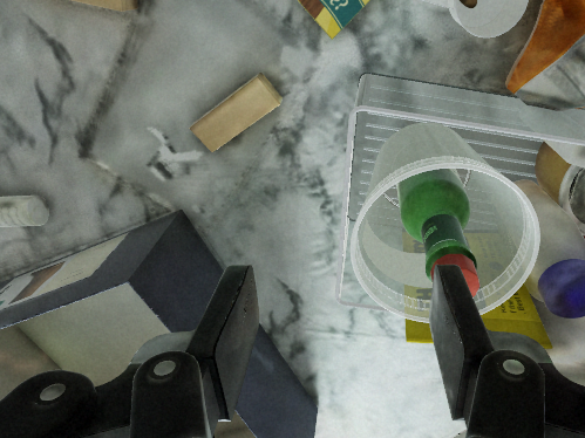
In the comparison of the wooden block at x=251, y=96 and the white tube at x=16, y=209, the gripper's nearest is the wooden block.
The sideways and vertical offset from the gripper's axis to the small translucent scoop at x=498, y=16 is 11.1 cm right and 6.5 cm up.
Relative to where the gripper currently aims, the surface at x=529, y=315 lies 12.6 cm right and 11.6 cm down.
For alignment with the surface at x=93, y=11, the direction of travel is left.
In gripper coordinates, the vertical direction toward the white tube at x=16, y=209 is down.
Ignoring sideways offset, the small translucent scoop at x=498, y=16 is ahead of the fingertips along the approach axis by 25.2 cm.
